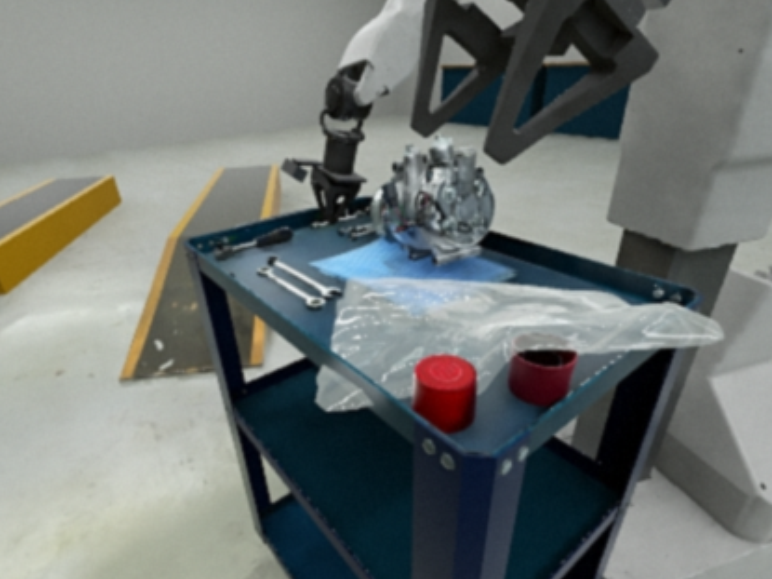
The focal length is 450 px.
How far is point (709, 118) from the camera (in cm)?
58.6
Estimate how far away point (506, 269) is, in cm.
64.3
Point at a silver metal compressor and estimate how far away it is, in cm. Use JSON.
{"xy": [445, 203], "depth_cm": 58.7}
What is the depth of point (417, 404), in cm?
38.4
